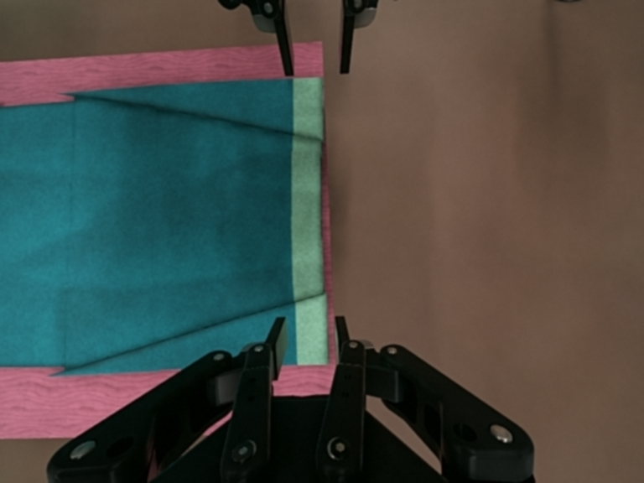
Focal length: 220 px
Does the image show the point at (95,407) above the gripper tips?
No.
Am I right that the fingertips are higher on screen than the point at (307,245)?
No.
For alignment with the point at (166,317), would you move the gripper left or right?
Hmm, left.
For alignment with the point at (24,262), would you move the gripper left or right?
Hmm, left.
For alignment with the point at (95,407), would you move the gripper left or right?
Hmm, left.
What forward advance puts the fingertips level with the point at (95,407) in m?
It's 0.033 metres.
